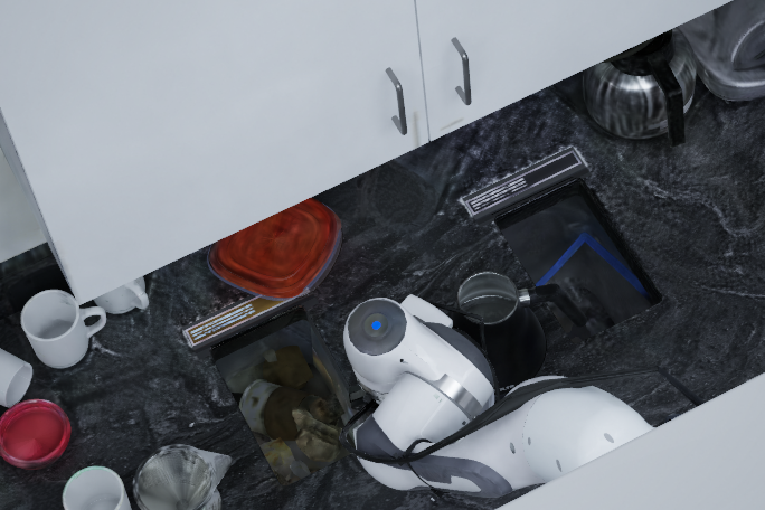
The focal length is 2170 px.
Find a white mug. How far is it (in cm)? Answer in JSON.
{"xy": [57, 345], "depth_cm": 292.1}
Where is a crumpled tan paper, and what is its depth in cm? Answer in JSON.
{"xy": [324, 441], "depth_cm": 310.4}
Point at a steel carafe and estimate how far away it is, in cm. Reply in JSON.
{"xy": [658, 102], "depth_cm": 305.0}
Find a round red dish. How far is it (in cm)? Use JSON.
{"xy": [34, 445], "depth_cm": 291.9}
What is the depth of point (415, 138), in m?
2.581
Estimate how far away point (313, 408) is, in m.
3.141
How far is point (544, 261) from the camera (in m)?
3.376
